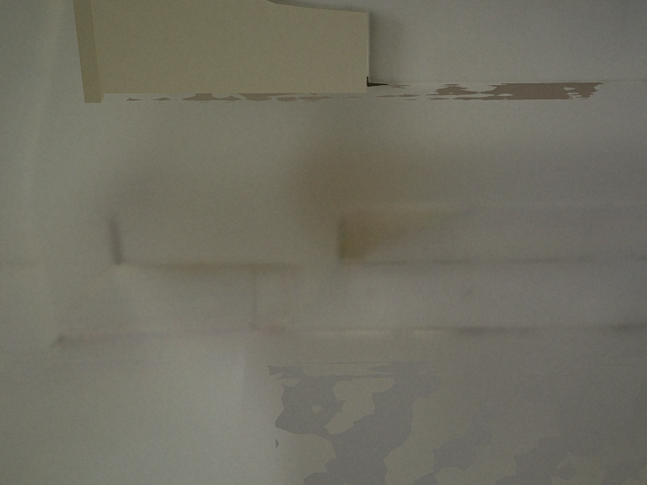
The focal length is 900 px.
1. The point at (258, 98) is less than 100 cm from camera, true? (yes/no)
Yes.
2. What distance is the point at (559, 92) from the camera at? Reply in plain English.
Along the camera's viewing axis, the point at (559, 92) is 69.4 cm out.
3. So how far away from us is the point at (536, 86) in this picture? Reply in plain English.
The distance from the camera to the point at (536, 86) comes out to 69.1 cm.
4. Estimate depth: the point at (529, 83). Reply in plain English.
The estimated depth of the point at (529, 83) from the camera is 69.0 cm.
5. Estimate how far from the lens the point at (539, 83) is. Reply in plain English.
Along the camera's viewing axis, the point at (539, 83) is 69.0 cm out.
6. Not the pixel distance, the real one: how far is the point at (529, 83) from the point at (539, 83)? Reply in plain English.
A string stretched from the point at (529, 83) to the point at (539, 83) would measure 0.8 cm.
